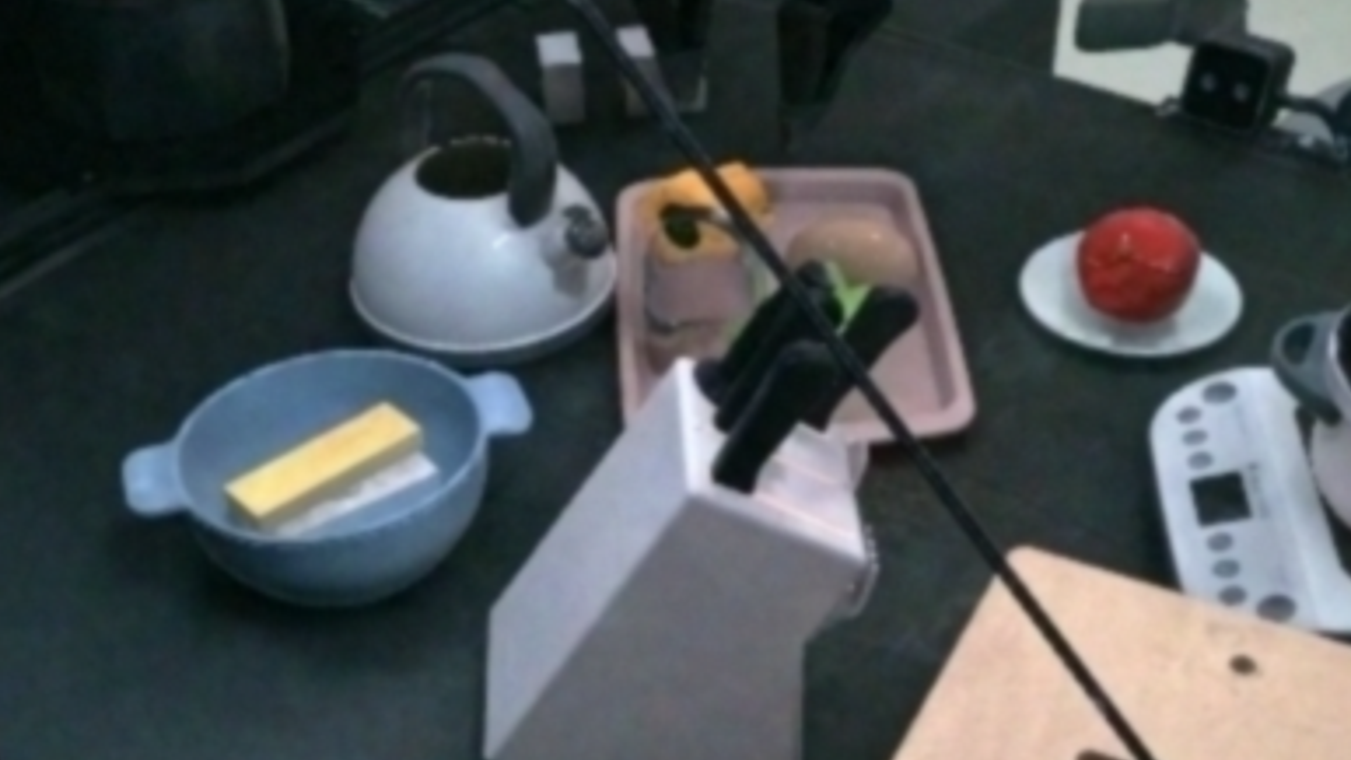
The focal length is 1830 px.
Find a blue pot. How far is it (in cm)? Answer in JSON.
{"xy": [379, 555], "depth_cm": 66.8}
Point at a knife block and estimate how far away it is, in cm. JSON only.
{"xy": [694, 583], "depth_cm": 56.7}
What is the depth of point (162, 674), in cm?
68.2
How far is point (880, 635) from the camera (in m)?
0.685
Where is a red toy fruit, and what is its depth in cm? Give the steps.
Position in the image: (1114, 274)
Edge pixels: (1078, 267), (1200, 267)
Size in the image = 1200 - 1078 = 122 px
True size: about 5.3 cm
Distance = focal length * true size / size in the image = 1830 * 5.3 / 122 = 79.5 cm
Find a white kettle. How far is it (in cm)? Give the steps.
Position in the image: (530, 236)
Edge pixels: (456, 367), (531, 101)
Size in the image = sqrt((531 - 456)^2 + (367 - 101)^2) = 276 px
True size: about 12.3 cm
Distance = focal length * true size / size in the image = 1830 * 12.3 / 276 = 81.6 cm
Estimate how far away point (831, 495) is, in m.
0.583
